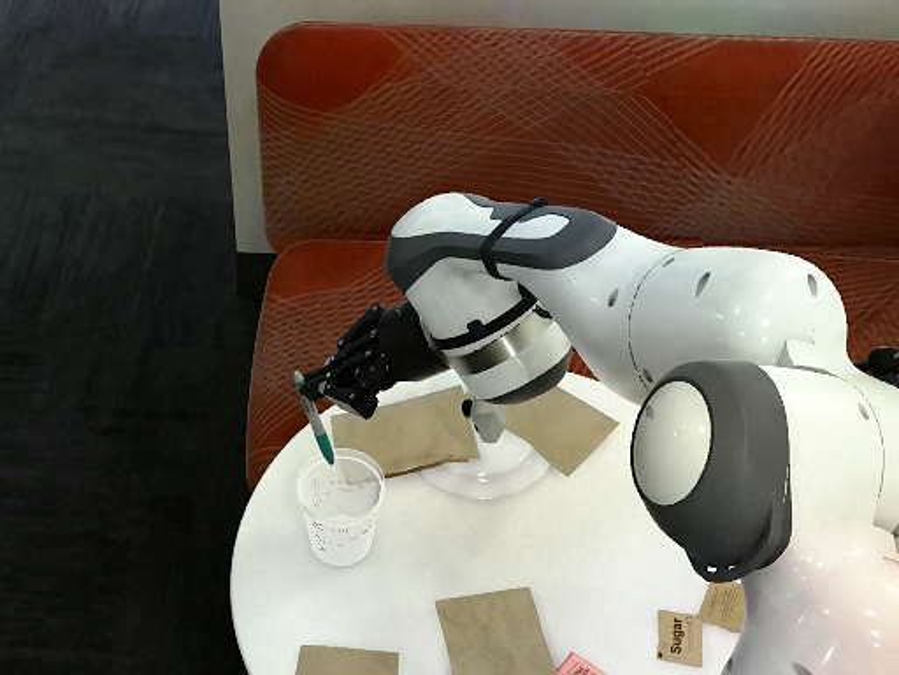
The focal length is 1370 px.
Operator: Find the distance between the clear plastic disc and the camera.
A) 1.6 m
B) 3.0 m
Robot: A) 1.6 m
Operator: Estimate how far the brown sugar packet @ (671, 630) lies from the clear cup @ (330, 512) in the physical scene.
A) 0.4 m
B) 0.2 m
C) 0.8 m
D) 0.1 m
Robot: A) 0.4 m
Operator: how wide is the brown sugar packet @ (671, 630), more than 0.02 m?
A) Yes
B) No
Robot: A) Yes
